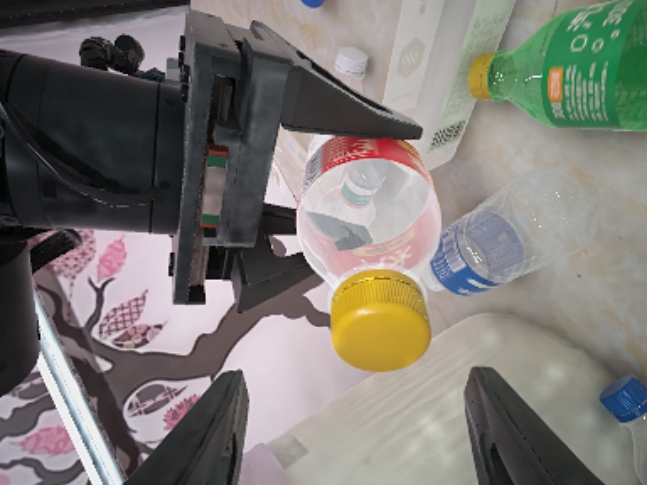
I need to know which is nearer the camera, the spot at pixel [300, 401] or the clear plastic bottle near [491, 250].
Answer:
The clear plastic bottle near [491, 250].
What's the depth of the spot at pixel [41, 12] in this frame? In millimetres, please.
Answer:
Approx. 653 mm.
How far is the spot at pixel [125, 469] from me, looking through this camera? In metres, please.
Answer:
Approx. 0.538 m.
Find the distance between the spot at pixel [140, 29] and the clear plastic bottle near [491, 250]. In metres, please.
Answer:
Approx. 0.798 m.
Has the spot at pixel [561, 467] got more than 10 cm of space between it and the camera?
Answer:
No.
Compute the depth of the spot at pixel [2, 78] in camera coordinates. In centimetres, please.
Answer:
Approx. 11.3 cm.
